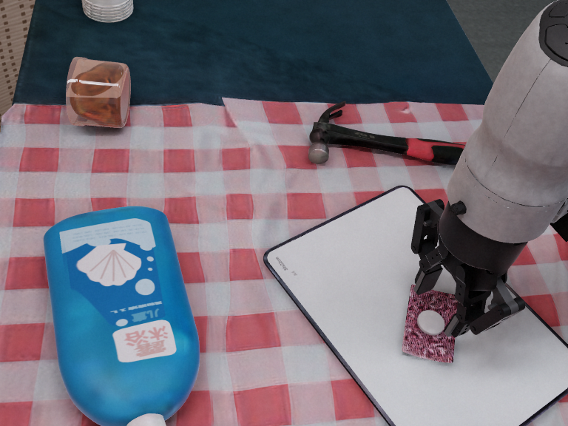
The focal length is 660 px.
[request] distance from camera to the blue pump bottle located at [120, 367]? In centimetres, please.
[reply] 58.1 cm
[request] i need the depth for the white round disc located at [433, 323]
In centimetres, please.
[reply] 70.5 cm
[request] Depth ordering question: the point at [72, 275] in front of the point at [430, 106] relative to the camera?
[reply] Yes
